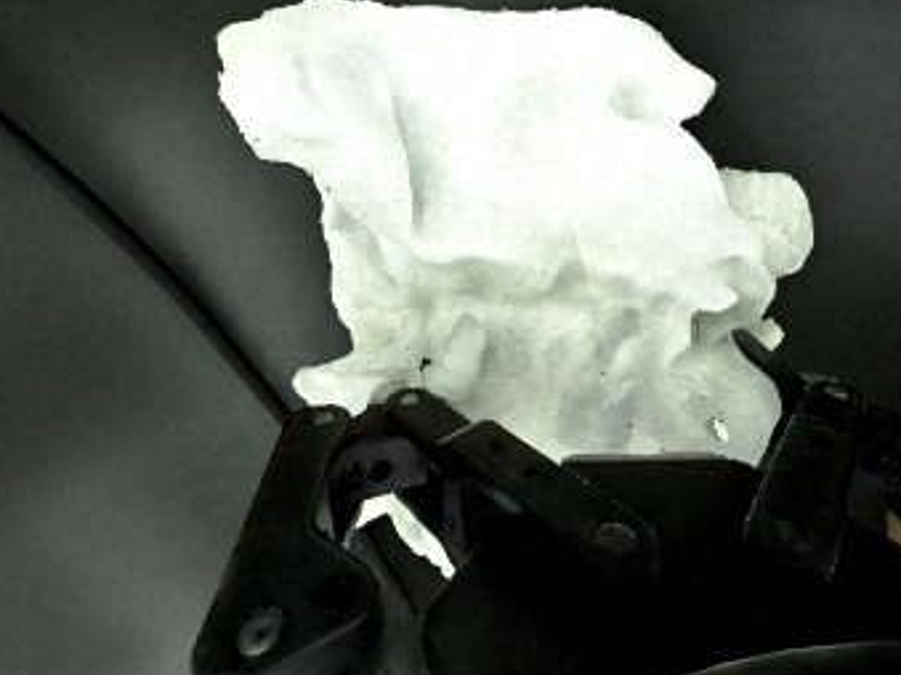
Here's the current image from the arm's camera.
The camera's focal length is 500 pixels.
I need to know whether the black cable located at 256,384 is less than 300 millimeters from the hand's fingertips.

yes

